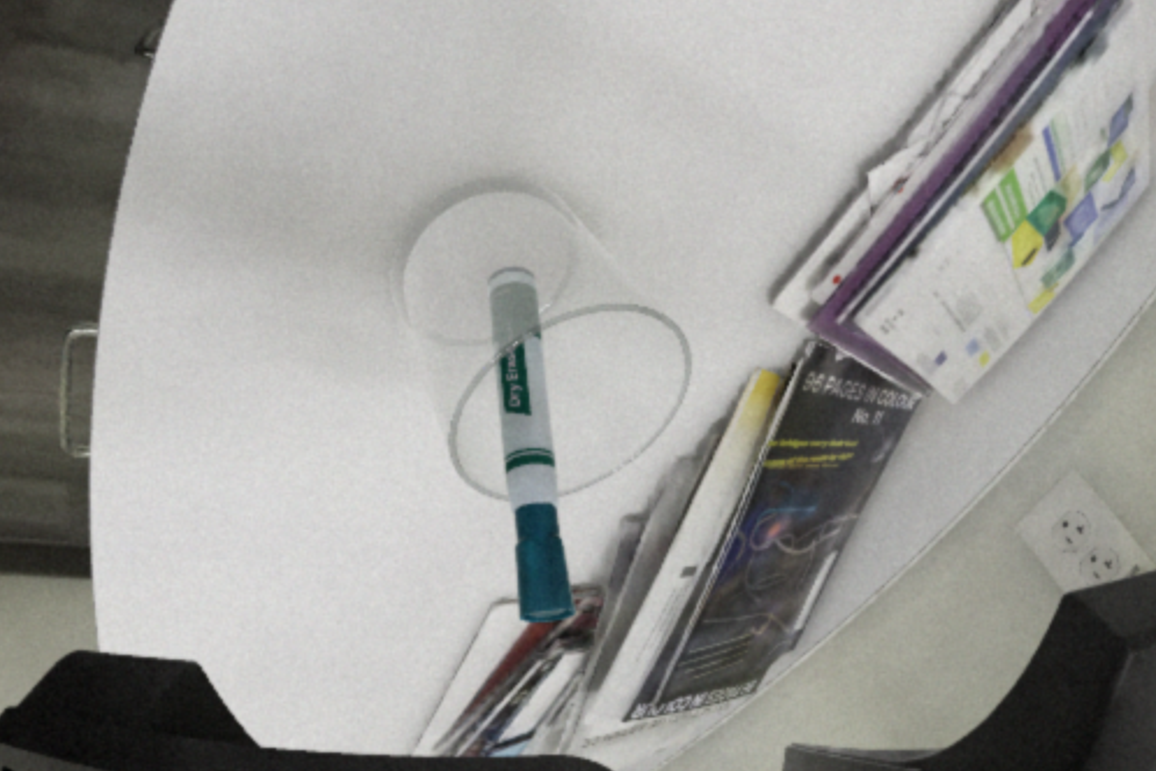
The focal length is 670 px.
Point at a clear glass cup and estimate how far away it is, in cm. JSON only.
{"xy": [625, 358], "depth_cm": 24.5}
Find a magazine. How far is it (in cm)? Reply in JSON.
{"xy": [1092, 17], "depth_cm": 23.3}
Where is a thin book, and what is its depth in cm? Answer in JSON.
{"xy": [1013, 203], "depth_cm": 30.5}
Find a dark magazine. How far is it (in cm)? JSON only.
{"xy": [811, 470], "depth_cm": 46.1}
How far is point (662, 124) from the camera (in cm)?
24.2
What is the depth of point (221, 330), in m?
0.219
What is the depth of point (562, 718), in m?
0.527
